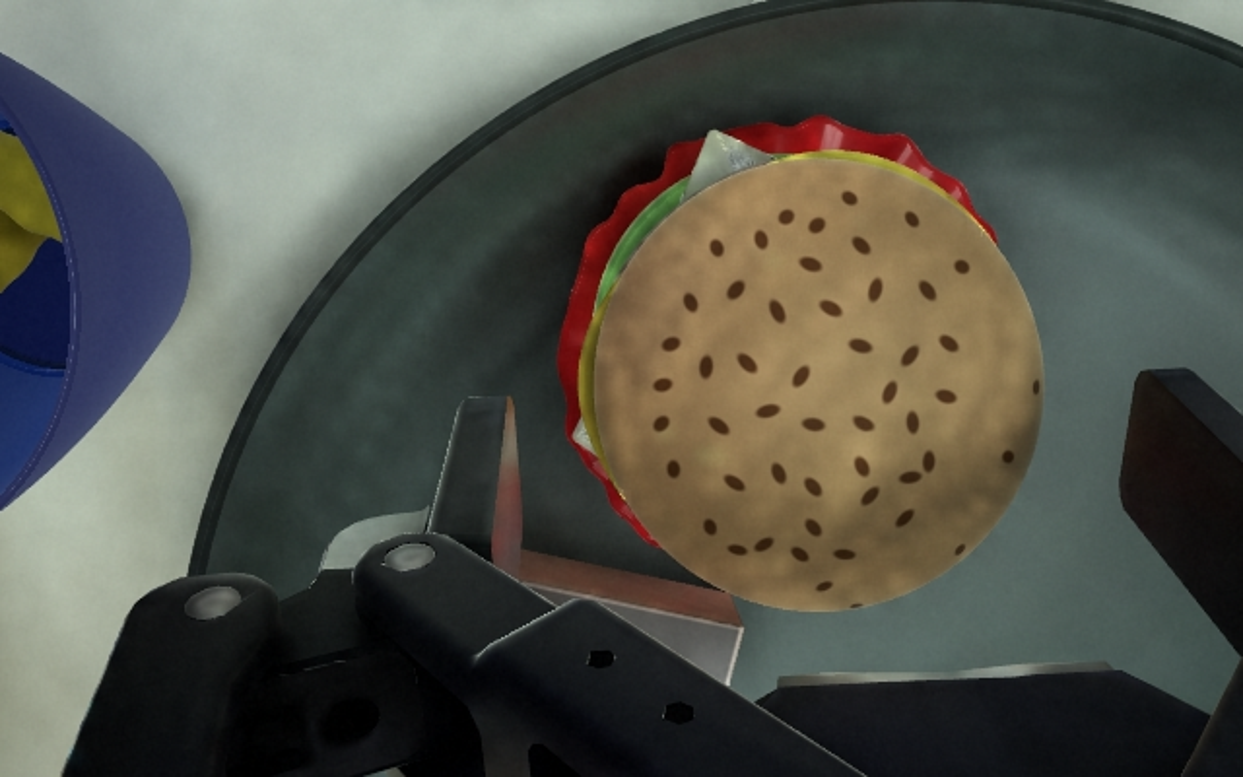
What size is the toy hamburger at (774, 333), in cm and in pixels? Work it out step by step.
Physical size: about 8.2 cm
Endpoints: (629, 188), (982, 541)
Apparent size = sqrt((982 - 629)^2 + (541 - 188)^2) = 499 px
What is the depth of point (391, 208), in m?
0.18
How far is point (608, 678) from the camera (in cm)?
9.2
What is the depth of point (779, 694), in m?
0.10
